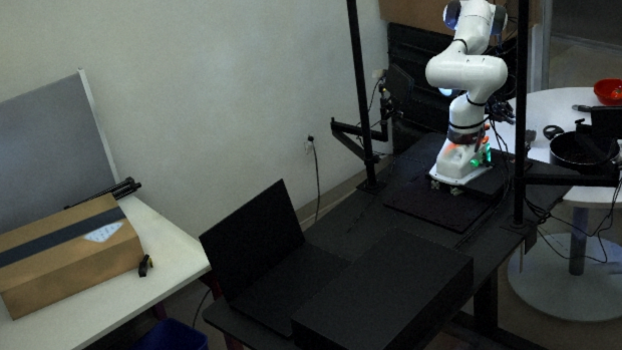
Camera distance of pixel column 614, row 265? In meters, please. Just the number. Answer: 3.25
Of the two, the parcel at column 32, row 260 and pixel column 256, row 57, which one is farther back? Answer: pixel column 256, row 57
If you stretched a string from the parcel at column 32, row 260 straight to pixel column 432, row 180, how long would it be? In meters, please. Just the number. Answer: 1.39
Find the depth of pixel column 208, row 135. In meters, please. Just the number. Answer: 3.29
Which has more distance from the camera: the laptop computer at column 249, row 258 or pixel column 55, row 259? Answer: pixel column 55, row 259
